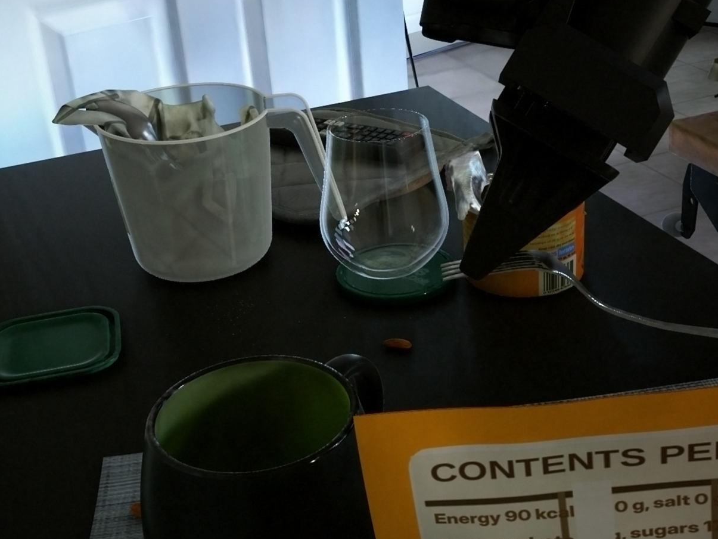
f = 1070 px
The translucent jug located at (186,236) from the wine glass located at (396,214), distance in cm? About 16 centimeters.
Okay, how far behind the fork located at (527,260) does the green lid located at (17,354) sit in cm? About 24 centimeters.
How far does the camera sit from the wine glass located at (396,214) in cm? About 71 centimeters.
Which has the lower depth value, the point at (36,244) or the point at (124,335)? The point at (124,335).
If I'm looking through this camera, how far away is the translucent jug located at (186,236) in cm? About 76 centimeters.
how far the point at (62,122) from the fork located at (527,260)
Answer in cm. About 42 centimeters.
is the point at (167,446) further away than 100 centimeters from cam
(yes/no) No.
